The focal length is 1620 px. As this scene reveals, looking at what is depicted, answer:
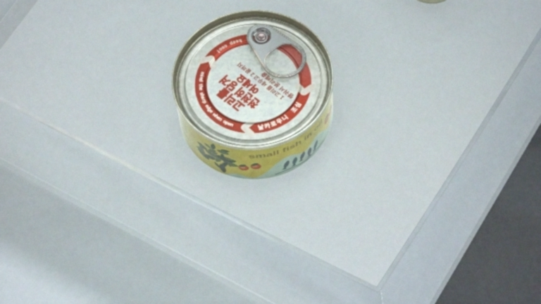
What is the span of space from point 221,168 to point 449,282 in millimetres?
870

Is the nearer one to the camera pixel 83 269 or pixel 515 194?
pixel 83 269

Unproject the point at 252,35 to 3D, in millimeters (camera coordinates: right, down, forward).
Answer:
(-9, -55, 768)

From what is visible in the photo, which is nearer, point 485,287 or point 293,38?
point 293,38

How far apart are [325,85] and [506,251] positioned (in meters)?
0.89

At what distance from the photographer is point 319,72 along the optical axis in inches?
29.84

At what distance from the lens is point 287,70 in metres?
0.76

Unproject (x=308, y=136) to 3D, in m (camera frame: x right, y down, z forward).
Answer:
(0.018, -0.007, 0.748)

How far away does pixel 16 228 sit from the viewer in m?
0.76

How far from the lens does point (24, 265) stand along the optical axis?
75.2 centimetres

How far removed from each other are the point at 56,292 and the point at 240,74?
13.2 cm

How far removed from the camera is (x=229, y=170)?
76.0cm

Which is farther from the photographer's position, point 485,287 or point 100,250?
point 485,287

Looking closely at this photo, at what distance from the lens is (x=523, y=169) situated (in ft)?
5.44

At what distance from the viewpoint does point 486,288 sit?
1.59 metres

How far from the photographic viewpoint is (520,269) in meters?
1.60

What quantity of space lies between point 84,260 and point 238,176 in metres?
0.08
